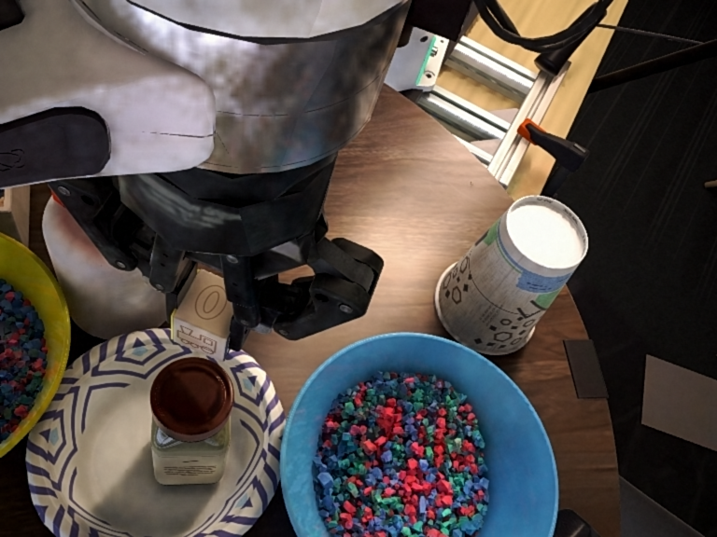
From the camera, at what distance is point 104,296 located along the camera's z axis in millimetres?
426

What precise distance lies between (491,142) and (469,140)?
43 millimetres

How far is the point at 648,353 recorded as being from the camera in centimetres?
185.2

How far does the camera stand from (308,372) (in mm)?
504

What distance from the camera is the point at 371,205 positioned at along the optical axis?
0.59 metres

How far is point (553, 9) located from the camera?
1.21m

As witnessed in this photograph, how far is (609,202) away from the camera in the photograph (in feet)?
6.90

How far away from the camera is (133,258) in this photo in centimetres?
30.3

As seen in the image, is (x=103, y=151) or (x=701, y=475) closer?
(x=103, y=151)

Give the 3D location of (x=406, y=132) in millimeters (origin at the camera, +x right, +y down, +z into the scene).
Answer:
(45, -127, 646)

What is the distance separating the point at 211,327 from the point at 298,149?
0.17 m

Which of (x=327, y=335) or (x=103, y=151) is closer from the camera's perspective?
(x=103, y=151)

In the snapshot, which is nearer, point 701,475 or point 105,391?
point 105,391

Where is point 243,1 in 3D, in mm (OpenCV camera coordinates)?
(-22, -52, 134)

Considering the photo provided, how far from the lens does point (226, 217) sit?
0.21 metres

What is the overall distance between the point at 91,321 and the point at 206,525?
0.508ft

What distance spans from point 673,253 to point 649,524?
3.490 feet
